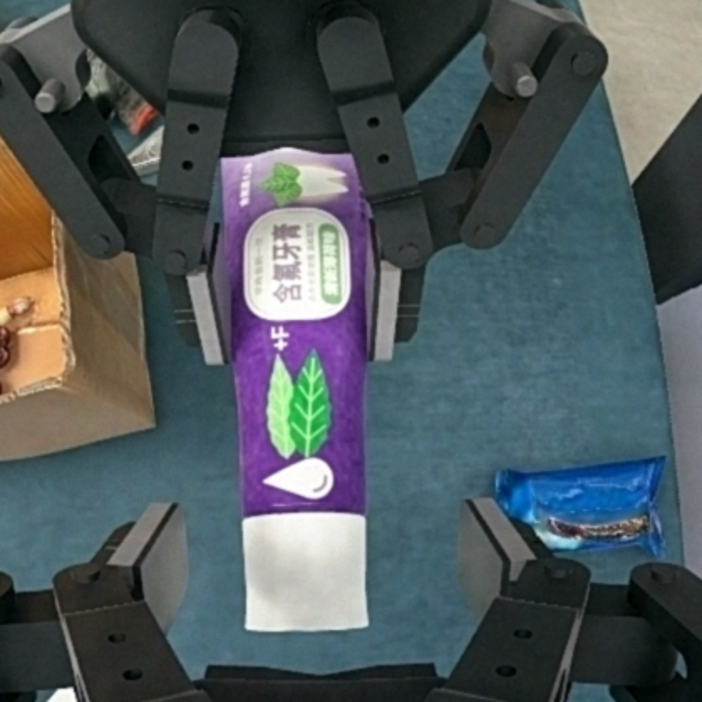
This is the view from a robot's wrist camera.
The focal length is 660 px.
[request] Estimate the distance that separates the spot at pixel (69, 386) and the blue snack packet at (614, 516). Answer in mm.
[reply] The distance is about 297 mm.
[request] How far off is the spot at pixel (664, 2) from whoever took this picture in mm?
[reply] Depth: 1526 mm.
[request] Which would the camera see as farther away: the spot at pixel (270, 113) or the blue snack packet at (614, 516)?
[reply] The blue snack packet at (614, 516) is the farther one.
